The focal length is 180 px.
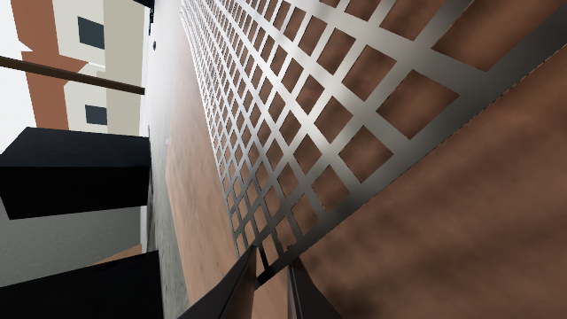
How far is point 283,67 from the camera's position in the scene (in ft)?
0.23

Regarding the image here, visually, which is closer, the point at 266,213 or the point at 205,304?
the point at 205,304

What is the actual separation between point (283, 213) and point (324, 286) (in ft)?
0.13

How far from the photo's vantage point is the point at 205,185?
21.4 cm

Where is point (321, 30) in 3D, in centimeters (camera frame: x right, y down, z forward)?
(1.7, -5.9, 8.3)

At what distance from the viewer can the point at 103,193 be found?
134.9cm

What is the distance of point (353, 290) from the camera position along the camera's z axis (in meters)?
0.07

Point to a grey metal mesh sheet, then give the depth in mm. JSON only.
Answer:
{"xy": [478, 84], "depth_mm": 28}

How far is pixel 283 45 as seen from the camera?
0.07 m

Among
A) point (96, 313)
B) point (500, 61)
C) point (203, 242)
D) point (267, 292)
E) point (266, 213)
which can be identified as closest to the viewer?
point (500, 61)

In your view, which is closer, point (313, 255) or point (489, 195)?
point (489, 195)

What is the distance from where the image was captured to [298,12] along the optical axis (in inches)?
3.76

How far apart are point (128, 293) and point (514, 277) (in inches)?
44.19

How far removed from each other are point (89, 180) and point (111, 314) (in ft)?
3.27

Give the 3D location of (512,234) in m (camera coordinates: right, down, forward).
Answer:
(0.050, 0.016, 0.040)

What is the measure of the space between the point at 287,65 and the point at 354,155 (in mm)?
43

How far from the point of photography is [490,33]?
4.3 cm

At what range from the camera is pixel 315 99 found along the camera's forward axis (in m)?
0.08
